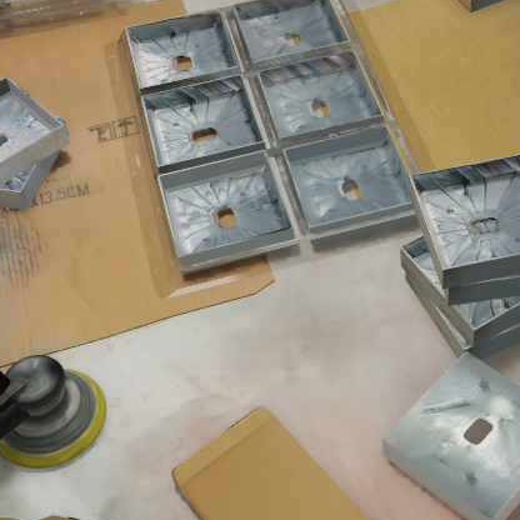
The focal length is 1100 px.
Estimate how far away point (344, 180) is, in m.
1.30
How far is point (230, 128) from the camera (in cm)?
137.2
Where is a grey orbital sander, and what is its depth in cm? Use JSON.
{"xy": [25, 415], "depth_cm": 105.6}
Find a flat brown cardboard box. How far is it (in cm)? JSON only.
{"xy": [244, 496], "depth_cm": 102.6}
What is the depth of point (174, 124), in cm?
138.1
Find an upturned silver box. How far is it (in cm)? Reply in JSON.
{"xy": [450, 400], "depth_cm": 106.9}
